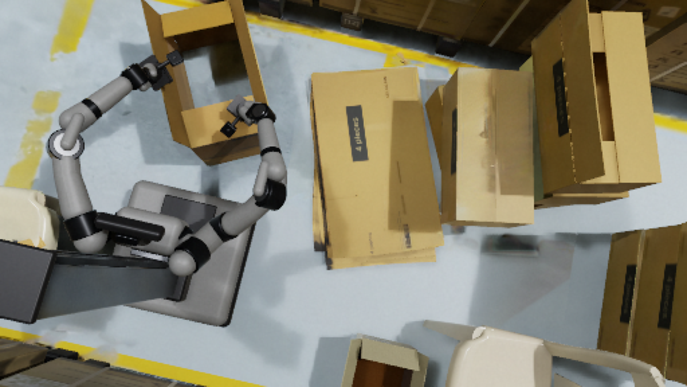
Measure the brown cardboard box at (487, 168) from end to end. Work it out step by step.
Actual size ≈ 56.3 cm
Opposite edges: (487, 68), (487, 227)
Size in pixels = 227 − 68 = 159 px
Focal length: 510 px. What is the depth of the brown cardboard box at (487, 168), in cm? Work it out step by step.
Depth = focal length × actual size ÷ size in pixels = 510 × 56.3 ÷ 159 = 180.6 cm
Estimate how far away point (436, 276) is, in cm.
215.8
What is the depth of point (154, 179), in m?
2.137
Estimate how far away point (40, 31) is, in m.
2.201
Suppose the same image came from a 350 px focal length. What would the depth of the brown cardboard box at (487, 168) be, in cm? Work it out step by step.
Depth = focal length × actual size ÷ size in pixels = 350 × 56.3 ÷ 159 = 123.9 cm
